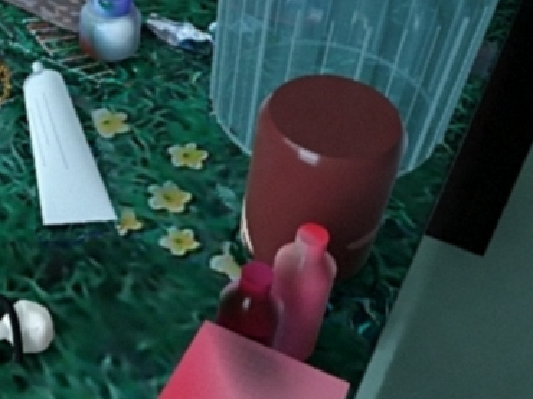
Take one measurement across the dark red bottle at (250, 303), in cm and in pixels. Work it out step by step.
Real span: about 4.2 cm
Endpoints: (243, 336), (261, 262)
Span in the image = sqrt((261 - 243)^2 + (336 - 262)^2) = 76 px
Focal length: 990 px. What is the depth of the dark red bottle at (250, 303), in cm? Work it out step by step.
Depth = focal length * real span / span in the image = 990 * 4.2 / 76 = 54.7 cm
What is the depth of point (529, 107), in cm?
151.1
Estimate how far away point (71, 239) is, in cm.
69.0
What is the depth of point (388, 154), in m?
0.60
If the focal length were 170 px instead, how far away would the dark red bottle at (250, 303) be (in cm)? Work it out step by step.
Depth = focal length * real span / span in the image = 170 * 4.2 / 76 = 9.4 cm
